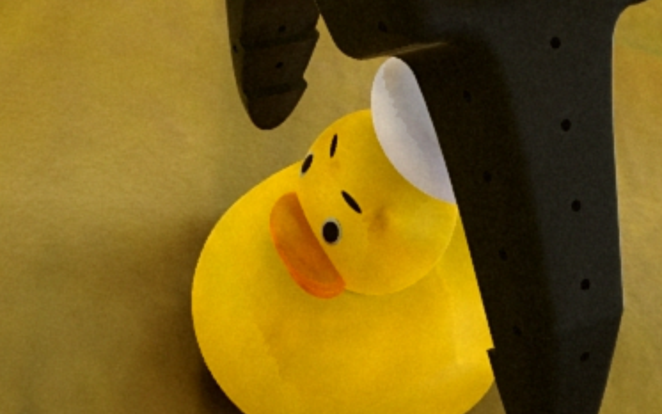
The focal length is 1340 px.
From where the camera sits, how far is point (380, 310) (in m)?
0.210

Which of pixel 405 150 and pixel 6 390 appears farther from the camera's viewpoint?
pixel 6 390

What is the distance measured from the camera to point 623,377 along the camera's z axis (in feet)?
0.810

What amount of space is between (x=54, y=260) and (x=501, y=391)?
92 mm

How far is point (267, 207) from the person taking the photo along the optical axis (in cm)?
21.7

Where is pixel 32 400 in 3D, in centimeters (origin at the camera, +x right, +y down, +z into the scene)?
(-4.7, 3.1, 21.6)

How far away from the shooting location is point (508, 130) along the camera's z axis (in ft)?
0.516

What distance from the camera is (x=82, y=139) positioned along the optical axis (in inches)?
9.86

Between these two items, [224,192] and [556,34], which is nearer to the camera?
[556,34]

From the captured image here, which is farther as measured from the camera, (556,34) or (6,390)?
(6,390)

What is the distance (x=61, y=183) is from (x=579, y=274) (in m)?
0.113

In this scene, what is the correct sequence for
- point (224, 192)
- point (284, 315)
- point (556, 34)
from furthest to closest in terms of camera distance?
point (224, 192) > point (284, 315) > point (556, 34)

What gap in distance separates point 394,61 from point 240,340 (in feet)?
0.165

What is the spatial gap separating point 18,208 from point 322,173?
0.069m

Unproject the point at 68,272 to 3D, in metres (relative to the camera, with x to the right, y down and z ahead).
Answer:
(-0.045, 0.011, 0.232)

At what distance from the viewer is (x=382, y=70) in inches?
7.47

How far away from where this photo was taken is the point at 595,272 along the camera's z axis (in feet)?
0.540

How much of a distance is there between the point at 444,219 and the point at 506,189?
3.7 cm

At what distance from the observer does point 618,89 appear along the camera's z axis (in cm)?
29.5

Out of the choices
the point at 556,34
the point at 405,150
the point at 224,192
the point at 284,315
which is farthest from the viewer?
the point at 224,192

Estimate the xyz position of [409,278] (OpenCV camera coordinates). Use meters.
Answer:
(0.012, 0.010, 0.198)

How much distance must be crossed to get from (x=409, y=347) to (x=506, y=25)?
0.233 ft

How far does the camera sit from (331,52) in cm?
28.1
